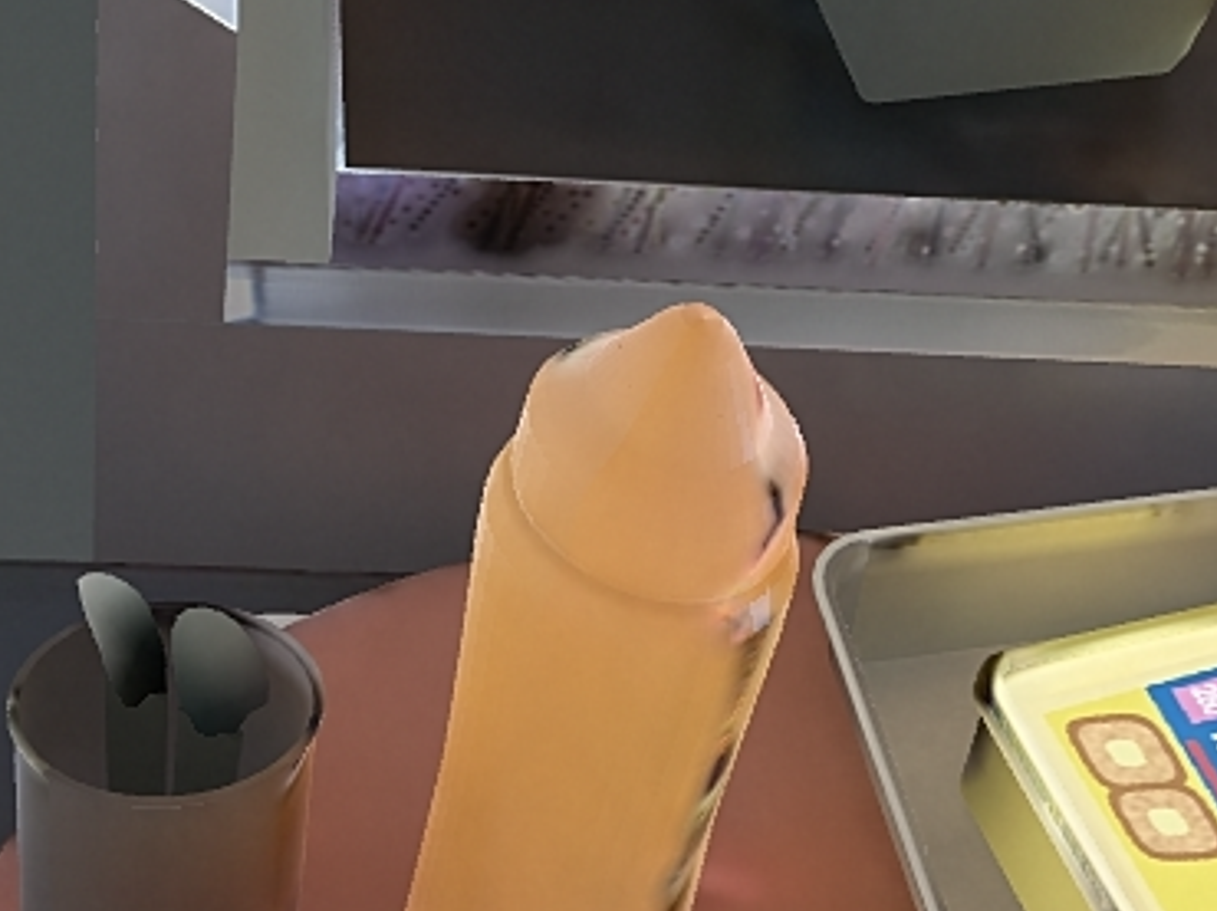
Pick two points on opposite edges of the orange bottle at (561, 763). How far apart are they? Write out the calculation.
Actual size ≈ 7.1 cm
Endpoints: (447, 730), (716, 810)
Size in the image = √((716 - 447)² + (810 - 730)²) = 281 px
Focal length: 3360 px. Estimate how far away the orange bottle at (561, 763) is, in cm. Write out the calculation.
Depth = focal length × actual size / size in the image = 3360 × 7.1 / 281 = 84.9 cm
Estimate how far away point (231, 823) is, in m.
0.847
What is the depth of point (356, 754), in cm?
105.9
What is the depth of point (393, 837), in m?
1.042
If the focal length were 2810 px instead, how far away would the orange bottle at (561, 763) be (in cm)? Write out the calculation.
Depth = focal length × actual size / size in the image = 2810 × 7.1 / 281 = 71.0 cm
